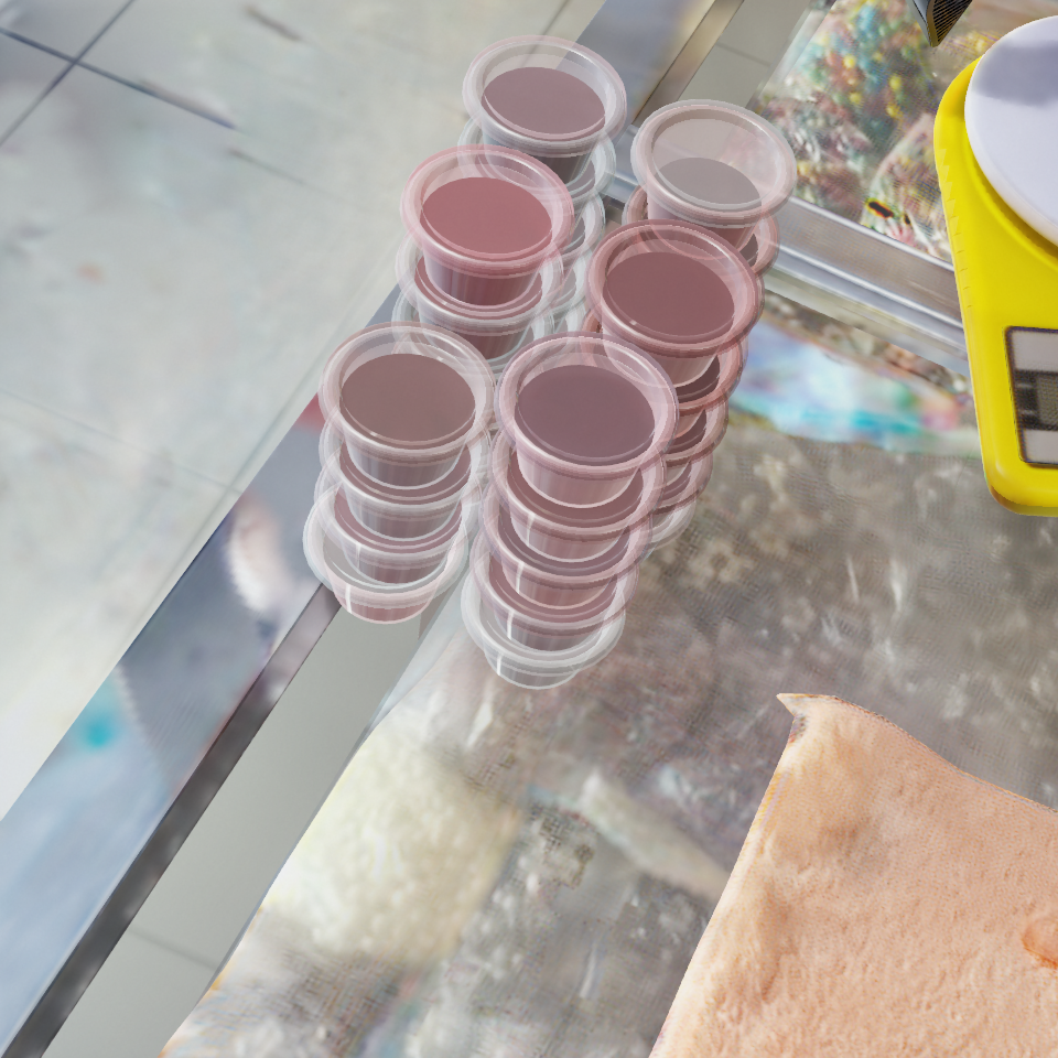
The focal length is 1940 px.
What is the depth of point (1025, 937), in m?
0.56
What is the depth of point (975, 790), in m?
0.58
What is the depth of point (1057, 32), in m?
0.75
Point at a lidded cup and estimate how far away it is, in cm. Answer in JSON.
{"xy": [710, 309], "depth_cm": 52.3}
